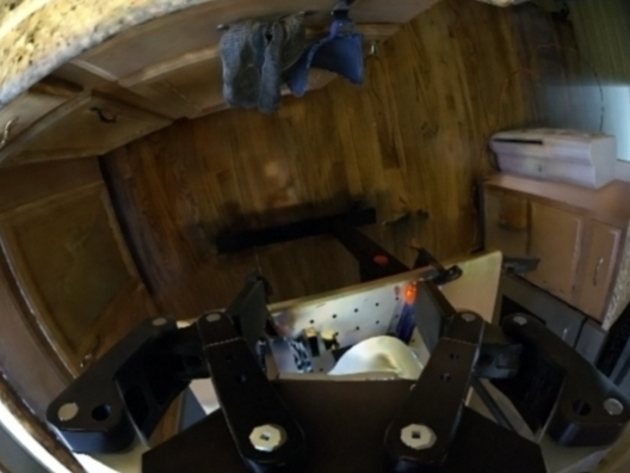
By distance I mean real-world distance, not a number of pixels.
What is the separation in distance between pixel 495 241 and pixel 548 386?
1418 millimetres

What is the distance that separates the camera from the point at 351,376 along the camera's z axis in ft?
0.215

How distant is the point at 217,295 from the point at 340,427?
1.251 m

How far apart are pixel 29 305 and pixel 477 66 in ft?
6.397

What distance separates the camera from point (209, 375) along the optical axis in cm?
8.7

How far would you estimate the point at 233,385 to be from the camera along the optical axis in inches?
2.10

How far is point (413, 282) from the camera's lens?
0.472 meters

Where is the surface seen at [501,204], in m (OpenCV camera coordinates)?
(0.855, -0.148, 1.106)

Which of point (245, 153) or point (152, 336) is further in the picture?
point (245, 153)

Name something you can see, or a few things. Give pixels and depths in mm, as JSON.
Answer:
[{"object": "dark grey towel", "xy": [244, 42], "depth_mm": 275}, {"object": "cabinet door", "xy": [82, 118], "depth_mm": 418}, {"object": "blue hanging cloth", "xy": [344, 55], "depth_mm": 421}, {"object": "white dehumidifier", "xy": [523, 149], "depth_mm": 1057}]

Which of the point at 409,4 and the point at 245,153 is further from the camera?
the point at 245,153

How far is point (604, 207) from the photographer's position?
636 millimetres

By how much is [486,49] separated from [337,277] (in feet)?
4.835

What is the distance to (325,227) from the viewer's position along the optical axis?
1119 millimetres

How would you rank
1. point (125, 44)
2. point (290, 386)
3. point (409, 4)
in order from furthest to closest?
point (409, 4) > point (125, 44) > point (290, 386)

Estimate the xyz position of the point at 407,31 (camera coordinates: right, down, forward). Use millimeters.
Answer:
(404, -944, 1022)

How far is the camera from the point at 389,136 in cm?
115.9

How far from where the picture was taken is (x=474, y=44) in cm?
109.4
